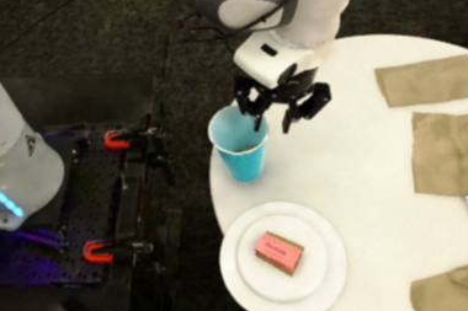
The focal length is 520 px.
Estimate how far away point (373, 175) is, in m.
0.86
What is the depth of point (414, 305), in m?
0.72
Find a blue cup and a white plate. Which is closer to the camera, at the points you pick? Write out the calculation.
Blue cup: at (224, 125), depth ≈ 87.9 cm
White plate: at (271, 285), depth ≈ 76.4 cm
Compare the depths: 76.4 < 87.9
Answer: white plate
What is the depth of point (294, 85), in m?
0.68
